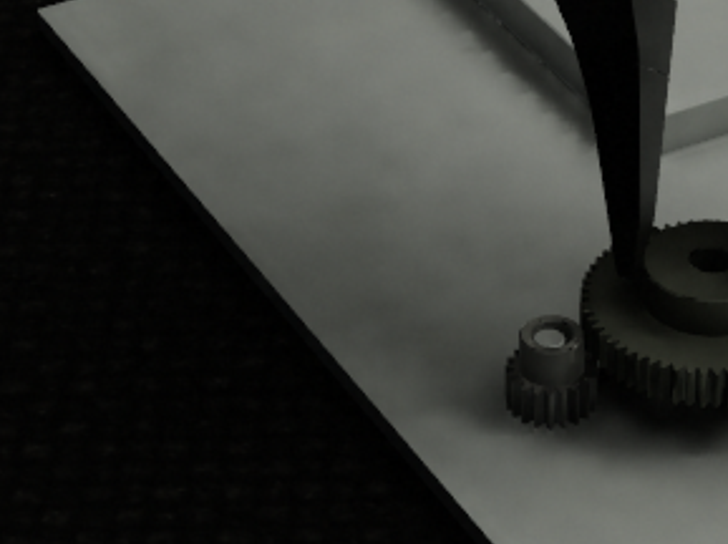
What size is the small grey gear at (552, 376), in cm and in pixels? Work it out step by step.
Physical size: about 2.7 cm
Edges: (552, 315), (552, 427)
Apparent size = 427 - 315 = 112 px
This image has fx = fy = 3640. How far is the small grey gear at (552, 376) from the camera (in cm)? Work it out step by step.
Depth = focal length * physical size / apparent size = 3640 * 2.7 / 112 = 87.8 cm
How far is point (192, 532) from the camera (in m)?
0.86
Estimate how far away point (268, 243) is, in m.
0.94
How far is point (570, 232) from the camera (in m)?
0.94
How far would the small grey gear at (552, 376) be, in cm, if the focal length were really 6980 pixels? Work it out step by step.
Depth = focal length * physical size / apparent size = 6980 * 2.7 / 112 = 168.3 cm
